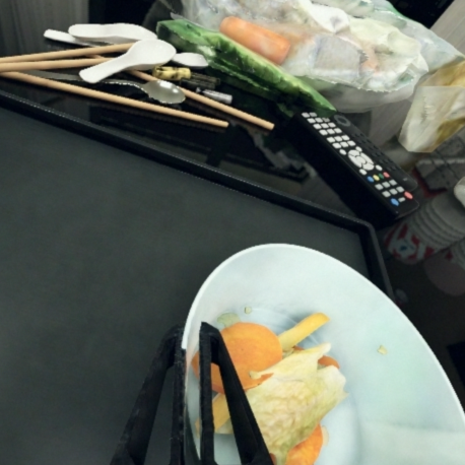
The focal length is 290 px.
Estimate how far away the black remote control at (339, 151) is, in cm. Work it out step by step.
Actual size: about 16.2 cm
Endpoints: (300, 111), (404, 216)
Apparent size = sqrt((404 - 300)^2 + (216 - 111)^2) = 148 px
Depth = focal length * actual size / apparent size = 290 * 16.2 / 148 = 31.7 cm
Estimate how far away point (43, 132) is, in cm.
22.7
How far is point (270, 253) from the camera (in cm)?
14.1
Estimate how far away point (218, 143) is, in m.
0.295
